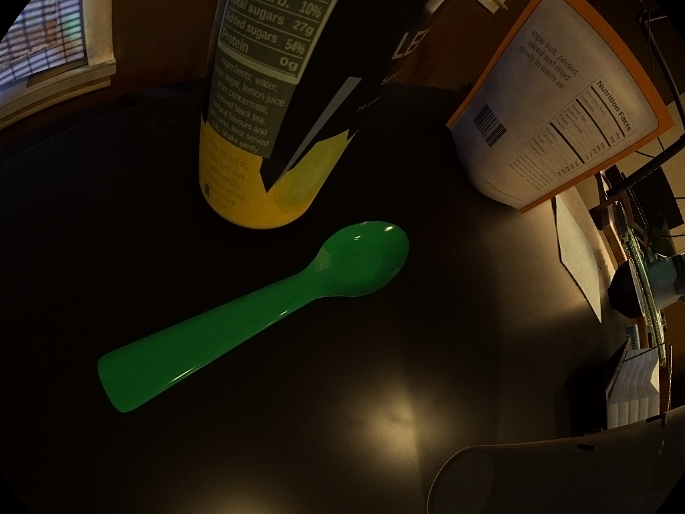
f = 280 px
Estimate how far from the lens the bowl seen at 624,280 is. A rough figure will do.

31 cm.

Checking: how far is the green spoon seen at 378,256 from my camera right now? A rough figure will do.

14 cm.

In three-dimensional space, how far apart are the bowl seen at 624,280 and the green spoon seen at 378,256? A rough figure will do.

51 cm.

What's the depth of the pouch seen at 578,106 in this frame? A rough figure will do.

13 cm.

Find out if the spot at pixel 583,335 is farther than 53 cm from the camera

No.

